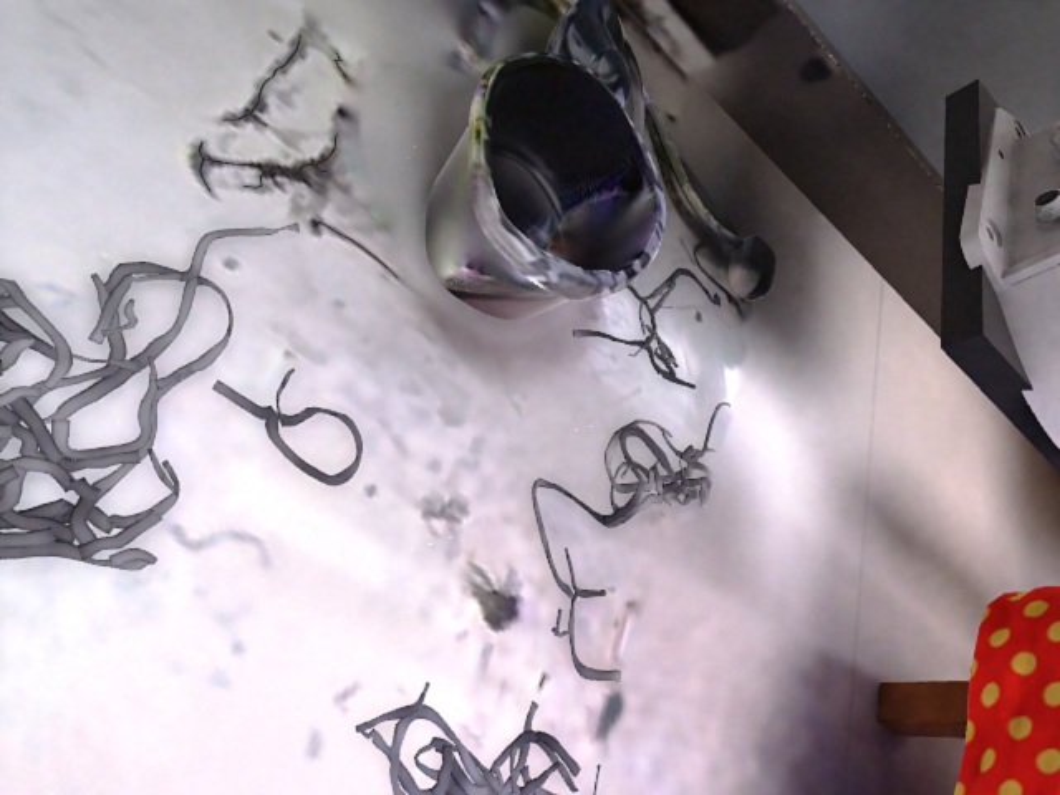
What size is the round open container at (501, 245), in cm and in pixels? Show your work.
True size ≈ 14.8 cm
Edges: (501, 319), (604, 84)
Size in the image = √((604 - 501)² + (319 - 84)²) = 257 px
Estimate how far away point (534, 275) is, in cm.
40.7
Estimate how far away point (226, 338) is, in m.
0.364
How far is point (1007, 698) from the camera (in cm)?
44.2
